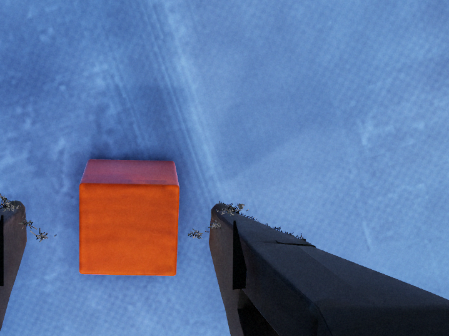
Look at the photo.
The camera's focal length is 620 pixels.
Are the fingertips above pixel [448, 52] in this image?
No.
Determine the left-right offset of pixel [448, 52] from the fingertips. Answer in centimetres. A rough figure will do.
9 centimeters to the right, approximately.
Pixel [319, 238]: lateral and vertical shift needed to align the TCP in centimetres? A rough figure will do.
Jog 6 centimeters to the right and 2 centimeters down.
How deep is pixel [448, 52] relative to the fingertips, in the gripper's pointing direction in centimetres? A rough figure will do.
3 centimeters ahead.
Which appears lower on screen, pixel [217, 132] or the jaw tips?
In the picture, the jaw tips appear lower than pixel [217, 132].
